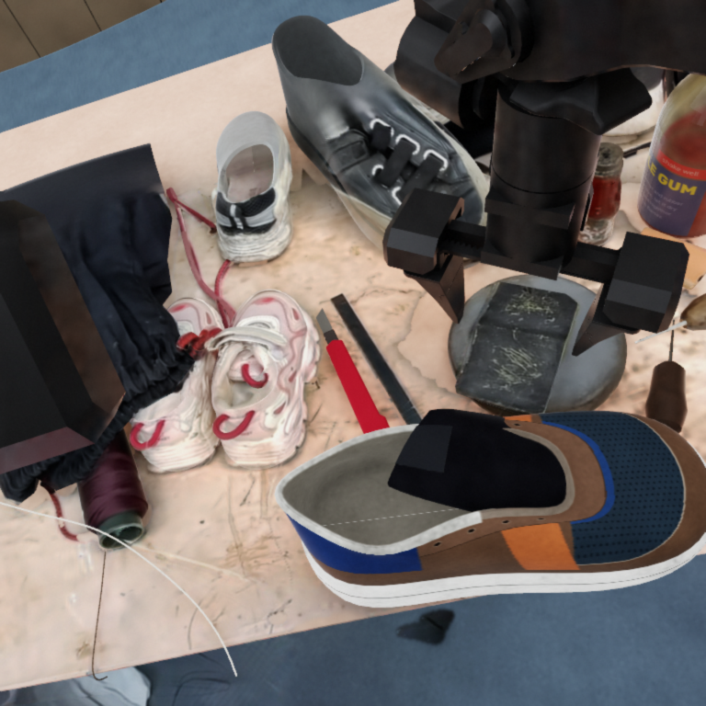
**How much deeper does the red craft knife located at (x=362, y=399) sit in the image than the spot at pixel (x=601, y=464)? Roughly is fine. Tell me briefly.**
Just about 5 inches.

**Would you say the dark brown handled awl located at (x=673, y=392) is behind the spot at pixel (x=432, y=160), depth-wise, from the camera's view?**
nope

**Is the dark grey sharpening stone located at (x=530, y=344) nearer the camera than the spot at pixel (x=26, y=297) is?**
nope

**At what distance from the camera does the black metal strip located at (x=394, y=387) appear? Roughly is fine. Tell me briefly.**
Roughly 21 inches from the viewpoint.

